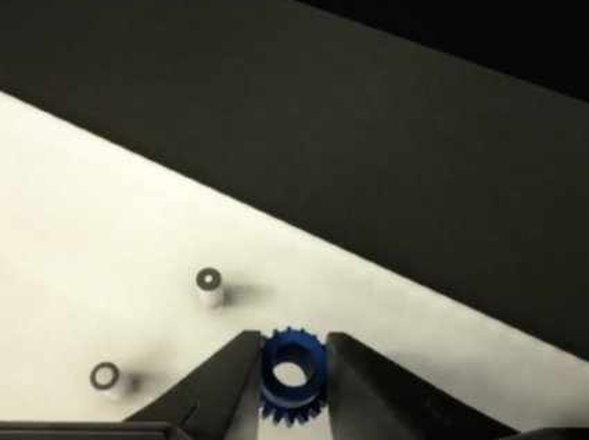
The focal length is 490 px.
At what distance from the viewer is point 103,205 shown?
17.9 cm

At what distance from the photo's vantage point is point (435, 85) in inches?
9.06

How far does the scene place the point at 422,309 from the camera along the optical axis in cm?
17.0

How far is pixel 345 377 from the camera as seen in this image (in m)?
0.089

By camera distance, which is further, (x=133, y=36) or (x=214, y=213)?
(x=133, y=36)

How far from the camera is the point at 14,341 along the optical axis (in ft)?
0.504

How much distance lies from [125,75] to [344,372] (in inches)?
7.06

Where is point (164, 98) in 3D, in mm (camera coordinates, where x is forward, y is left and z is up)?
(213, 57, 53)

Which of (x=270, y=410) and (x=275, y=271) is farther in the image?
(x=275, y=271)

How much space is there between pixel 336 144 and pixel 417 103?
46 mm

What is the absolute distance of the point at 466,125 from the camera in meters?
0.220

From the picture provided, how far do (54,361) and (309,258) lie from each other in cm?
9.0

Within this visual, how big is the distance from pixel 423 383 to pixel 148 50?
0.201 meters

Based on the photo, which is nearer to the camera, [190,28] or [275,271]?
[275,271]

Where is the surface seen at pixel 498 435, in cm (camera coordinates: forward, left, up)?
(6.1, -2.6, -2.7)

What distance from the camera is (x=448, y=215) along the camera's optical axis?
0.197 meters

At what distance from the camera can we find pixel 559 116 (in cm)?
22.7

